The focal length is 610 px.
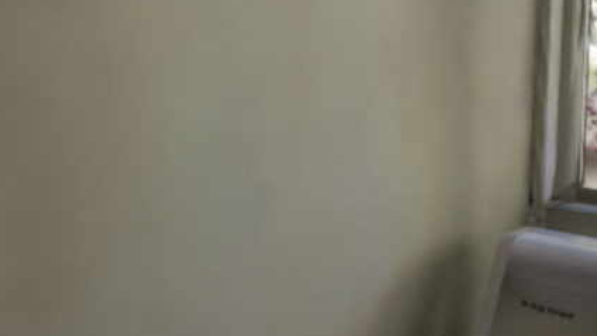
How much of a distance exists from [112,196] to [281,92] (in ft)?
0.458

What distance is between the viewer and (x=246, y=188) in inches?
15.69

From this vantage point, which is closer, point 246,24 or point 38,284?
point 38,284

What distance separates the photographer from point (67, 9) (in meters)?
0.295

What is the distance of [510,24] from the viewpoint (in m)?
0.665

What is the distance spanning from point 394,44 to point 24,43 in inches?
12.15

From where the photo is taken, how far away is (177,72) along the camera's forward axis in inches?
13.71

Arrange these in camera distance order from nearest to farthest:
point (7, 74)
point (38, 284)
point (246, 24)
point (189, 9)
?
point (7, 74)
point (38, 284)
point (189, 9)
point (246, 24)

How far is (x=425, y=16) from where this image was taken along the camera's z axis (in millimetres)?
537

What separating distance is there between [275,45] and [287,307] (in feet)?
0.597

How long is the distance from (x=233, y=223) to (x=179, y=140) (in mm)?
70

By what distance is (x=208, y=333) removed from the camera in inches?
15.28

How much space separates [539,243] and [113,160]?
1.215 feet

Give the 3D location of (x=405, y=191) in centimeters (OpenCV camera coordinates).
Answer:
(9.3, 2.0, 54.0)

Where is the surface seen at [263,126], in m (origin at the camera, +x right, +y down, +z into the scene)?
(-0.023, -0.028, 0.404)

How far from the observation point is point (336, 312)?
1.586ft

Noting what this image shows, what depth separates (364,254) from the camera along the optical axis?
0.504 metres

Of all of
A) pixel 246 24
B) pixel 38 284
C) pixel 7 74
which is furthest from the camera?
pixel 246 24

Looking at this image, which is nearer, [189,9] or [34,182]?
[34,182]

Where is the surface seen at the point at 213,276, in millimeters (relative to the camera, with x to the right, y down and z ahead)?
(-53, 66, 386)

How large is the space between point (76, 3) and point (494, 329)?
40.7 cm

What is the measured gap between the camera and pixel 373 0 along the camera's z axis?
0.478 metres
